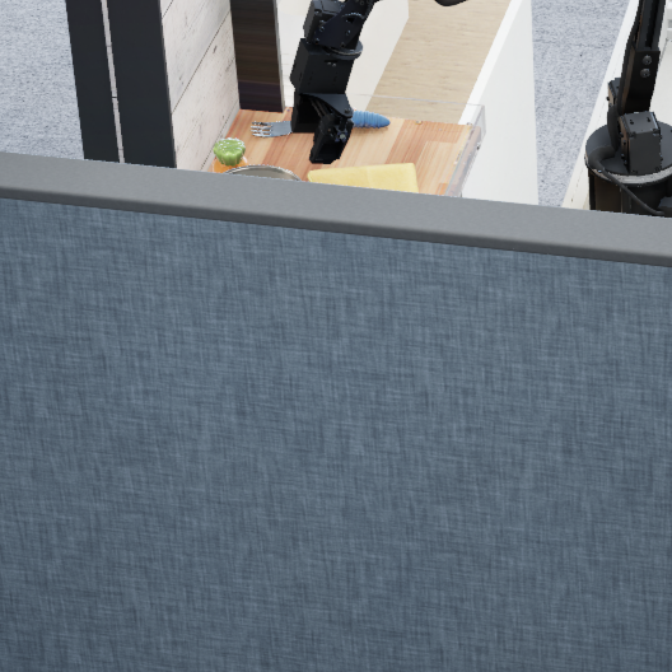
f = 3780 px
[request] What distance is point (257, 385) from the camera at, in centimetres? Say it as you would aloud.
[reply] Three hundred thirty-eight centimetres
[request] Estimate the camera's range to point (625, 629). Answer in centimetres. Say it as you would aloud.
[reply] Three hundred forty-four centimetres
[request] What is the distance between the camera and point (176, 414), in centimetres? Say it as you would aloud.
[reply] Three hundred forty-three centimetres
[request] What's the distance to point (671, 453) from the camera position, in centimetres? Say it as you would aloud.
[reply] Three hundred thirty centimetres
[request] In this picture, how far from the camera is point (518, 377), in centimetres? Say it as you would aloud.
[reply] Three hundred thirty centimetres
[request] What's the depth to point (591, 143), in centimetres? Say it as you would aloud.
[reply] Three hundred fifty-seven centimetres
